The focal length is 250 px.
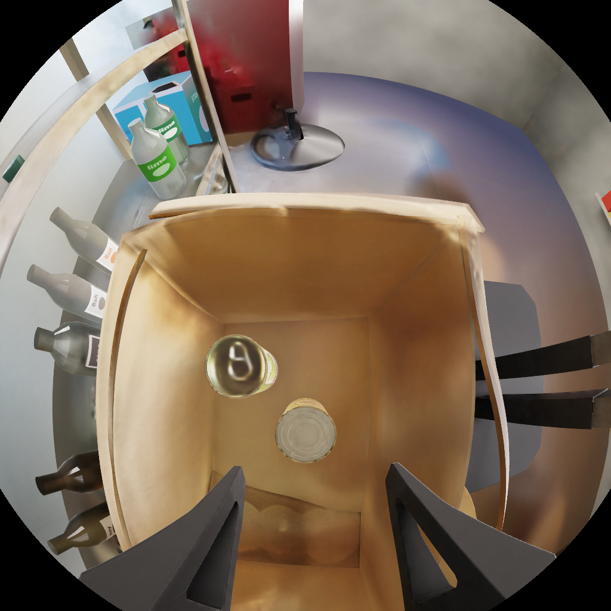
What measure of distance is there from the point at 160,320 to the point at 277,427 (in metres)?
0.133

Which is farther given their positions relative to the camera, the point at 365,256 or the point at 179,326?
the point at 179,326

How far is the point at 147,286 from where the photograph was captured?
144 mm

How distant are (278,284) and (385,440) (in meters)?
0.189

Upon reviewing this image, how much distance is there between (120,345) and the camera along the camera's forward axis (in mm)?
117

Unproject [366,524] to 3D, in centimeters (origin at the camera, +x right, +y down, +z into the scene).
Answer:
(7.5, 27.2, 21.2)

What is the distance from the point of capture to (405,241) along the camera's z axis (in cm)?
13.8

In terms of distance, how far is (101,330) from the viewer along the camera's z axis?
102mm

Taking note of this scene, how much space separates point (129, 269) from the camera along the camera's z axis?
0.122 metres

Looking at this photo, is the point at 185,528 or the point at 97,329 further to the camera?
the point at 97,329

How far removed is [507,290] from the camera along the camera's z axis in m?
0.576

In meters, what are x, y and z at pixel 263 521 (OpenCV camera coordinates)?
(-0.054, 0.277, 0.225)

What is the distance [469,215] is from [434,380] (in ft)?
0.355

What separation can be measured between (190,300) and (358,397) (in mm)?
226

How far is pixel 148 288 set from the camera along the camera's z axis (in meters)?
0.146

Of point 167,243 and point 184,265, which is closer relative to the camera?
point 167,243

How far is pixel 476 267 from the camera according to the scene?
4.69 inches
